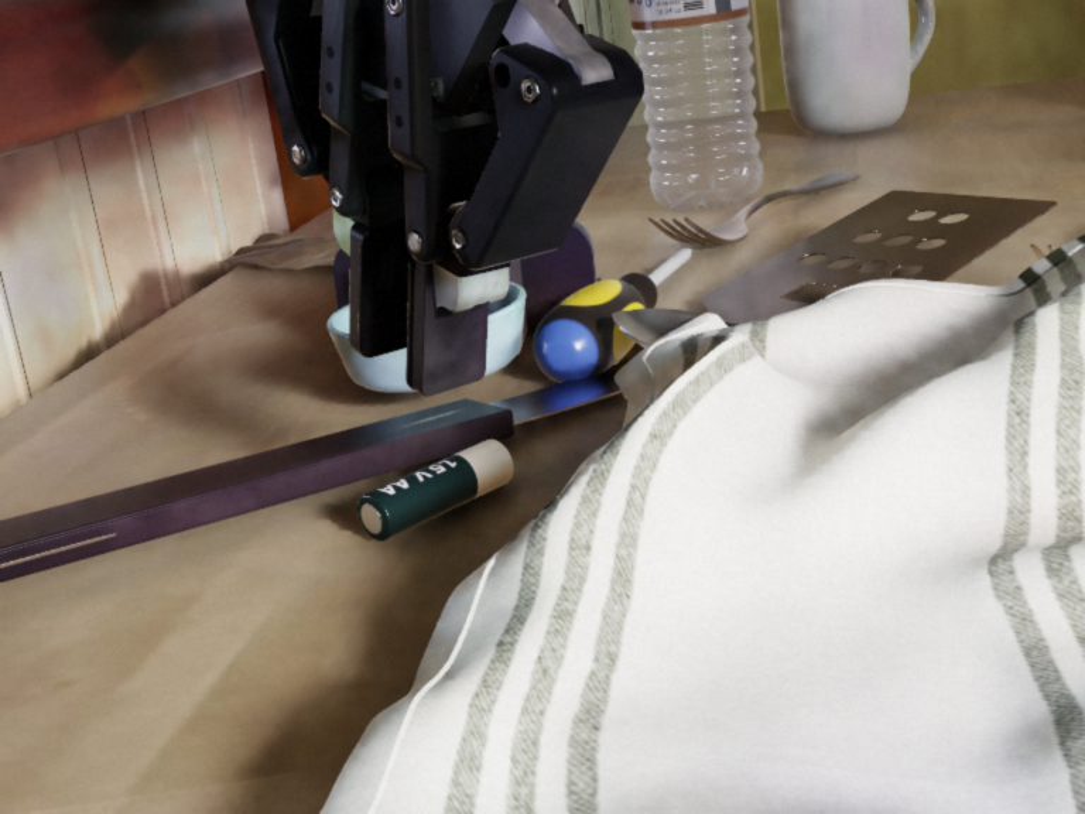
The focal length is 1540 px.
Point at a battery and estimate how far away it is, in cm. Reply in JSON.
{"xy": [440, 478], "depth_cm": 43.5}
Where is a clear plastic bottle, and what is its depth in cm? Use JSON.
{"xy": [692, 150], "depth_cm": 80.2}
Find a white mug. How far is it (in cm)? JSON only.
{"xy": [844, 65], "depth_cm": 96.5}
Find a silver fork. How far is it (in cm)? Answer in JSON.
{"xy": [735, 229], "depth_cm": 74.3}
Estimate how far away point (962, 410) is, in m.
0.37
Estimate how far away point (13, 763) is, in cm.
33.5
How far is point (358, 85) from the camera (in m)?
0.38
